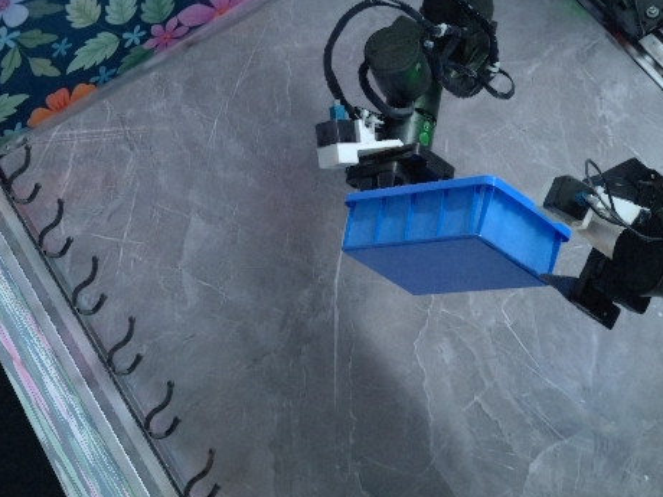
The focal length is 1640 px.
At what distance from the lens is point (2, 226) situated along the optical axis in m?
1.502

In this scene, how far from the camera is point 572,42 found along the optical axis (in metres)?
1.989

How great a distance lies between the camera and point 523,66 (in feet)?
6.506

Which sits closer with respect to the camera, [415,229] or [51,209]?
[415,229]

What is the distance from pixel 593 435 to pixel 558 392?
0.062m

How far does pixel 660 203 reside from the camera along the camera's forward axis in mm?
1429

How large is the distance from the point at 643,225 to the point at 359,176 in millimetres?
458

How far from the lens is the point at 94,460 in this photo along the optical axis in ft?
3.548

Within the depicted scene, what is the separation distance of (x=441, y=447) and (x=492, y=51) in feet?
1.385

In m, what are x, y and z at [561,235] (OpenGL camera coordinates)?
(0.222, 0.012, -1.581)

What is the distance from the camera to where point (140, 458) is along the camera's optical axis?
135.0 cm

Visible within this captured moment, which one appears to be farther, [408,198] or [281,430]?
[281,430]

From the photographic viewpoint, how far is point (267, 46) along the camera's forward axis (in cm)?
207.3

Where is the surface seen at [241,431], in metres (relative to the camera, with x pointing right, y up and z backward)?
(-0.098, -0.199, -1.794)

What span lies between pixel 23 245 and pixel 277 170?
544mm

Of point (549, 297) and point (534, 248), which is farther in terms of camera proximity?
point (549, 297)

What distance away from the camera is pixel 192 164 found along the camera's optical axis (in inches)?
78.59

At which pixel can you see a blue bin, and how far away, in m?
(441,235), 1.536 m
